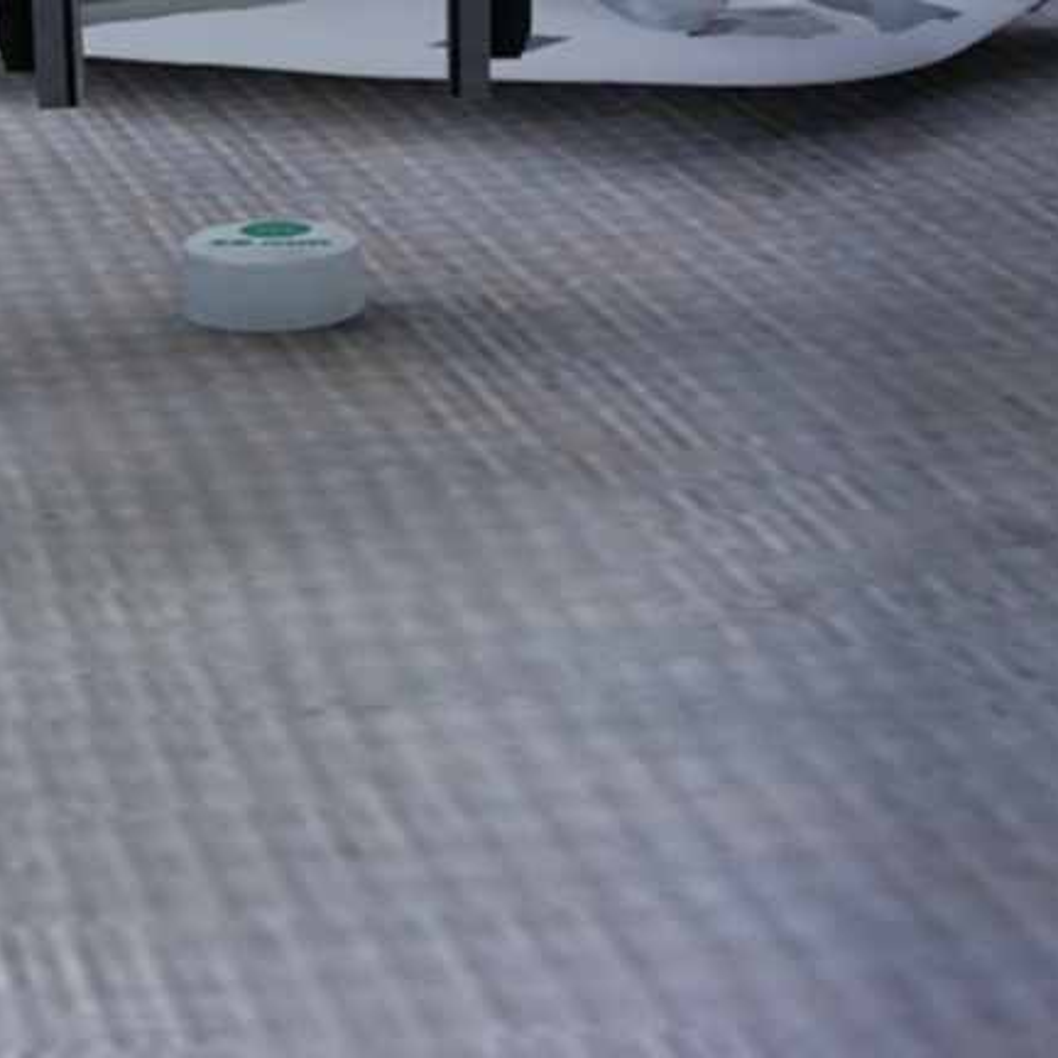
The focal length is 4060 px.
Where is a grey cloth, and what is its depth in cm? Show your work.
Pixel: (647, 13)
Endpoints: (607, 9), (734, 28)
Size in the image = √((734 − 607)² + (28 − 9)²) = 128 px
Physical size ≈ 2.6 cm
Depth = focal length × physical size ÷ size in the image = 4060 × 2.6 ÷ 128 = 82.5 cm
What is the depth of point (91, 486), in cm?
59.6
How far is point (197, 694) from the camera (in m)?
0.510
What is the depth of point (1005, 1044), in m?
0.402
